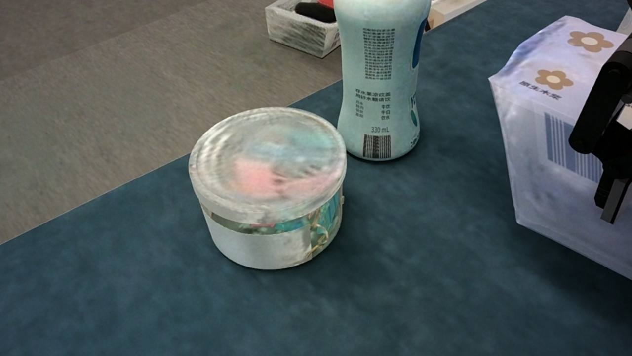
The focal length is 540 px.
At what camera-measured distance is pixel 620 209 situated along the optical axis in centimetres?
27.6

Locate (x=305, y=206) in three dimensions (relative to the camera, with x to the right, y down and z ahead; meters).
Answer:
(-0.006, 0.018, 0.334)

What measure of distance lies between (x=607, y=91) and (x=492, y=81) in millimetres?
116

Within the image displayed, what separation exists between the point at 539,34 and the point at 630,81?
0.165m

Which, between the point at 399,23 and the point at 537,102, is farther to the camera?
the point at 399,23

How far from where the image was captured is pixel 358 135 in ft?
1.423

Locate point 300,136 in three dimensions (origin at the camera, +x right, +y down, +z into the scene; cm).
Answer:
(-1.1, -2.9, 37.8)

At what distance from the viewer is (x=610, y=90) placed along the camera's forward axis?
226 mm

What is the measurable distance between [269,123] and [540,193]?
18.6 centimetres

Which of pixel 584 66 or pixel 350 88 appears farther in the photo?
pixel 350 88

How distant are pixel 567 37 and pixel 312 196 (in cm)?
20.1

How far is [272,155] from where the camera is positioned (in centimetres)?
36.5

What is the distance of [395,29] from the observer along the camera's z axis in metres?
0.362

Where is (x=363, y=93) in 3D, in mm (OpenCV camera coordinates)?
(36, -63, 407)

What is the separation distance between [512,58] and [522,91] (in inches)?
1.34

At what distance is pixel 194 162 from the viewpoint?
1.188 ft

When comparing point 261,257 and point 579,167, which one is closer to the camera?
point 579,167

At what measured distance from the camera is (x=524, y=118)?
12.87 inches

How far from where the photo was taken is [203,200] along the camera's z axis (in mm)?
346

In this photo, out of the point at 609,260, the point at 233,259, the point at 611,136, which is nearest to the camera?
the point at 611,136

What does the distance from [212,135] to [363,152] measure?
125 millimetres

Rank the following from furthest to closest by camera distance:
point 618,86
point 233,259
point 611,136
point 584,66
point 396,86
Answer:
1. point 396,86
2. point 233,259
3. point 584,66
4. point 611,136
5. point 618,86

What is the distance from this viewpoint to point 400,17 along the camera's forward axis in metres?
0.357
